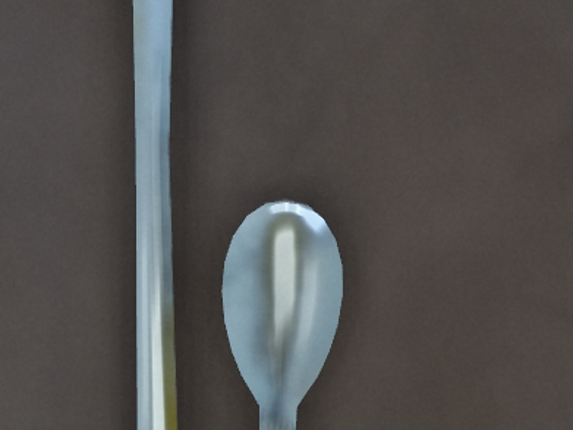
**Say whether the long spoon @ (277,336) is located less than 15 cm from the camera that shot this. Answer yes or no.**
Yes.

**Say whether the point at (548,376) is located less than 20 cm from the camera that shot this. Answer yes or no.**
Yes.

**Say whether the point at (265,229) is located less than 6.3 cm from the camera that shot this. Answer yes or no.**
No.

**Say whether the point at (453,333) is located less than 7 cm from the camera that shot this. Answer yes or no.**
No.

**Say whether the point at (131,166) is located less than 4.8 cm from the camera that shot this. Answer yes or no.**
No.

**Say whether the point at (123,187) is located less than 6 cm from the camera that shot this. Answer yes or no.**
No.

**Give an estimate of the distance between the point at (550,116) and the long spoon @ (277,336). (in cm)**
4.1 cm.

